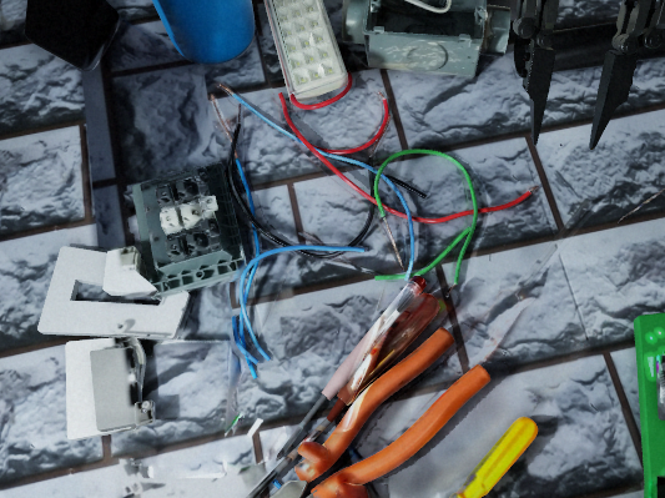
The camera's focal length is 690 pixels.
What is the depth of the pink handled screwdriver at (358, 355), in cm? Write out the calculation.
Real span ≈ 15.9 cm
Edges: (277, 455), (422, 277)
Span in the image = sqrt((422 - 277)^2 + (455 - 277)^2) = 230 px
Distance = focal length * real span / span in the image = 690 * 15.9 / 230 = 47.7 cm
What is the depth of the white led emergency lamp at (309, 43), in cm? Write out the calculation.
Real span ≈ 5.0 cm
Edges: (277, 52), (335, 37)
Span in the image = sqrt((335 - 277)^2 + (52 - 37)^2) = 60 px
Distance = focal length * real span / span in the image = 690 * 5.0 / 60 = 57.5 cm
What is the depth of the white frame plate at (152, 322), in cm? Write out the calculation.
Real span ≈ 10.5 cm
Edges: (48, 288), (190, 295)
Span in the image = sqrt((190 - 48)^2 + (295 - 288)^2) = 142 px
Distance = focal length * real span / span in the image = 690 * 10.5 / 142 = 51.0 cm
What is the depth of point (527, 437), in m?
0.454
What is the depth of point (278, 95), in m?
0.571
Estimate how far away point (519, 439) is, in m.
0.453
